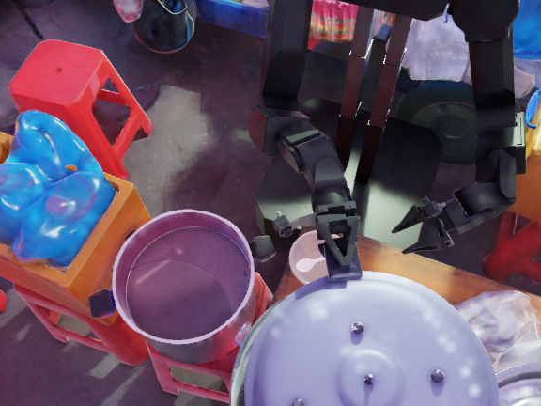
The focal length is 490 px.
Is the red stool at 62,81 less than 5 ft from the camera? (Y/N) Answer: N
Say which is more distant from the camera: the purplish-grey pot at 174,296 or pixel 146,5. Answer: Pixel 146,5
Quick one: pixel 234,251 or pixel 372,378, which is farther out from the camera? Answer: Pixel 234,251
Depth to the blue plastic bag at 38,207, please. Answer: 3.8 ft
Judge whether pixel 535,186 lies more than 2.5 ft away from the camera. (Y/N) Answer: Y
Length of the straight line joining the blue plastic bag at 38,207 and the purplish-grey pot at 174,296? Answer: 1.3 ft
